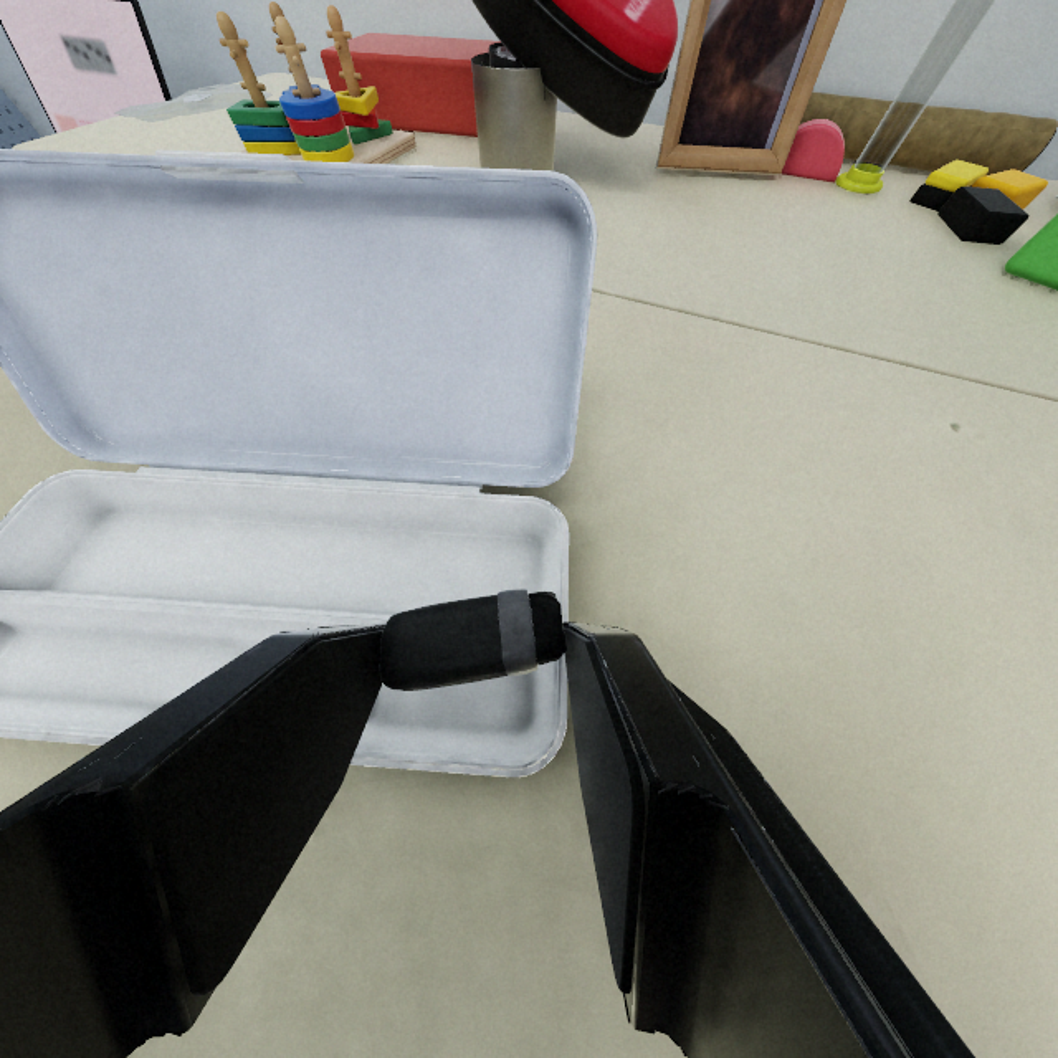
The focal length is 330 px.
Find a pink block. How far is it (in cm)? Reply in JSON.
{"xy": [822, 152], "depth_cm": 31.4}
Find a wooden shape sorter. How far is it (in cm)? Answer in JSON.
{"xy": [285, 28], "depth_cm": 25.2}
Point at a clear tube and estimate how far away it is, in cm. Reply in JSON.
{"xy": [873, 167], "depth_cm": 30.3}
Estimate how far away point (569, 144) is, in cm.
37.2
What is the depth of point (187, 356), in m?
0.120
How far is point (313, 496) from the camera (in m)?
0.128
